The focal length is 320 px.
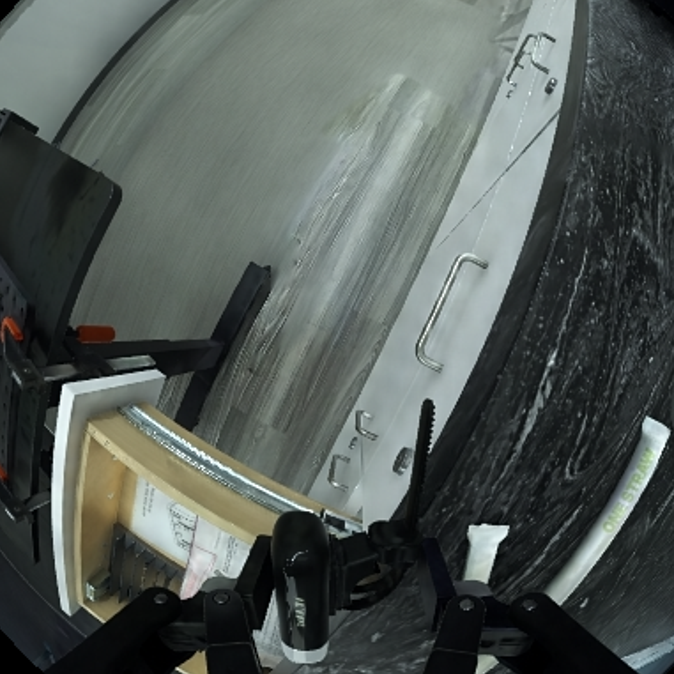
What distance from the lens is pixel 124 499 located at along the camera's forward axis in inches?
12.40

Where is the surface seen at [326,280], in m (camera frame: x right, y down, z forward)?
(-0.034, -0.179, 1.008)

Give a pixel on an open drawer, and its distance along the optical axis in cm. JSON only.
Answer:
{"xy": [119, 413], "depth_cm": 27.7}

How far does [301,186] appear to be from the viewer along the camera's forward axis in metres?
1.012

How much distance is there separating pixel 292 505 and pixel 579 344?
28.1 centimetres

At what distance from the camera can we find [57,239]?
234 millimetres

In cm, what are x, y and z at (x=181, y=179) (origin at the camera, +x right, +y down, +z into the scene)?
(-61.2, -60.0, 104.4)

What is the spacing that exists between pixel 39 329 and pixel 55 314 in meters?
0.036

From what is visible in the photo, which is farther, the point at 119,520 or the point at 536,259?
the point at 119,520

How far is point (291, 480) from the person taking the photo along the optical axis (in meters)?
1.023

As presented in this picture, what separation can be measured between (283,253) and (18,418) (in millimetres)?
883

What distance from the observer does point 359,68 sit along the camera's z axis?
99.2 cm

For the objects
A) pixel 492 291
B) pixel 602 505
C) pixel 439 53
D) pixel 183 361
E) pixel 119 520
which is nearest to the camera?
pixel 602 505

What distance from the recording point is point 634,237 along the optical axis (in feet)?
0.422

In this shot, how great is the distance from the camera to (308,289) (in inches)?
39.86

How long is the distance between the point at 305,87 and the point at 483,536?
141.7 centimetres

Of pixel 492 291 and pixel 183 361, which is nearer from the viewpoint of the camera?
pixel 492 291

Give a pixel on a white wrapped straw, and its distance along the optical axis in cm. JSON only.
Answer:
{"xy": [658, 436], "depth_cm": 11.8}

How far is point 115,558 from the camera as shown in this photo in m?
0.288
